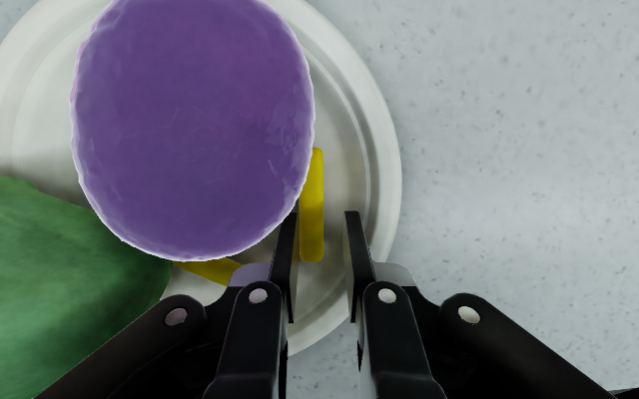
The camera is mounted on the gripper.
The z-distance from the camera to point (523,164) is 12.4 cm.
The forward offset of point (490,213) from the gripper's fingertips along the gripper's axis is 1.9 cm.
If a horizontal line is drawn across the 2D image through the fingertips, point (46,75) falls above it.
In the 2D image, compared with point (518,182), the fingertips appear lower.
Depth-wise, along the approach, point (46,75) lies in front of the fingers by 2.5 cm.
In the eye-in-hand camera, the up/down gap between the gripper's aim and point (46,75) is 6.0 cm up.
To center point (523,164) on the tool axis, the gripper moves 10.1 cm to the right and 2.0 cm up.
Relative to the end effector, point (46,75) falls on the left.
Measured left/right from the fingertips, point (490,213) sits 8.7 cm to the right.
